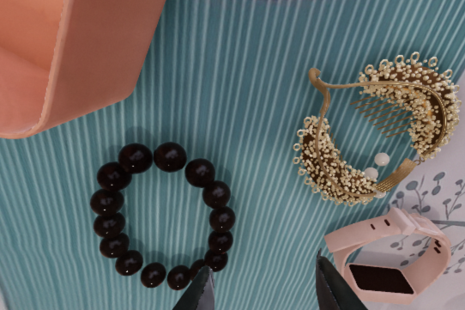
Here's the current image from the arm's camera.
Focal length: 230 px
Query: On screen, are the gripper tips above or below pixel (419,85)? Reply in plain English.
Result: In the camera image, the gripper tips are below pixel (419,85).
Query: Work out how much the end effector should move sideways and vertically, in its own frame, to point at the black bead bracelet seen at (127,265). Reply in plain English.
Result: To center the black bead bracelet seen at (127,265) on the tool axis, the gripper moves 82 millimetres to the left and 32 millimetres down.
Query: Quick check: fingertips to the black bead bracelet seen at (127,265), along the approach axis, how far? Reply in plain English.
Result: The approach-axis offset between the TCP and the black bead bracelet seen at (127,265) is 29 millimetres.
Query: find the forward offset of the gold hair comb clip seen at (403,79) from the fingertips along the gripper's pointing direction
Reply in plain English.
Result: In the pointing direction, the distance still to close between the jaws and the gold hair comb clip is 38 millimetres.
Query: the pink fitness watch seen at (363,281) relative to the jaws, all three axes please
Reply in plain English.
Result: For the tool tip to get to the pink fitness watch, move it 66 millimetres to the right, 54 millimetres down and 30 millimetres forward.
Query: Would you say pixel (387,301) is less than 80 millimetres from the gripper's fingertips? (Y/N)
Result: N
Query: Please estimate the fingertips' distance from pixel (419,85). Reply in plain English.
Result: From the end effector fingertips to pixel (419,85) it is 101 millimetres.
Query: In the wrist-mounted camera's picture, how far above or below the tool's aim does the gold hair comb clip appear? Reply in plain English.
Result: The gripper's vertical error to the gold hair comb clip, expressed in its own frame, is 72 millimetres up.
